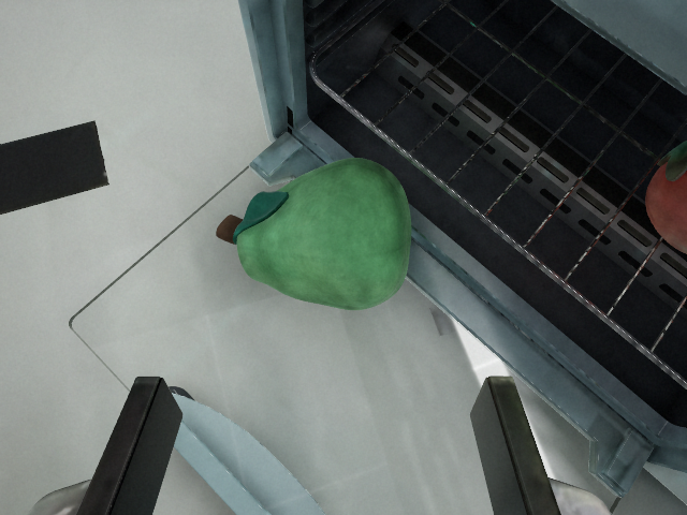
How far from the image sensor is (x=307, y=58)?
0.610 feet

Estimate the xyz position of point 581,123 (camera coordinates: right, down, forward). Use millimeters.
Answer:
(144, -81, 243)

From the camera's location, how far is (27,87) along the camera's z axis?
0.275 m

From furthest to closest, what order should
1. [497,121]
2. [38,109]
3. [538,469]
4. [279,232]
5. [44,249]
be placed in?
1. [38,109]
2. [44,249]
3. [497,121]
4. [279,232]
5. [538,469]

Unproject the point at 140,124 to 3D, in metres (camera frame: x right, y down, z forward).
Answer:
(-0.137, -0.090, 0.272)

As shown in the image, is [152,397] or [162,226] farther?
[162,226]

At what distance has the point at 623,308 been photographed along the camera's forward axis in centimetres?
21.3

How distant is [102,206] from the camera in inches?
10.02

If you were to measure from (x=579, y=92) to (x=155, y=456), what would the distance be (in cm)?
28.7

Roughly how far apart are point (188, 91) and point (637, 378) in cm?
32.1

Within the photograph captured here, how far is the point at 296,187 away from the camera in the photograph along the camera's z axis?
0.580ft

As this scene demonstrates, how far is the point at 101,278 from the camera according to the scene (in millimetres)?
242

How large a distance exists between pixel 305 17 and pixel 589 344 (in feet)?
0.673

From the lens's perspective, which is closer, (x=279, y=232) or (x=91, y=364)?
(x=279, y=232)

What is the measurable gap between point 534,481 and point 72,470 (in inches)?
9.12

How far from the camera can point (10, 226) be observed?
247 mm

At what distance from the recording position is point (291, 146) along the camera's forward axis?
22.2cm
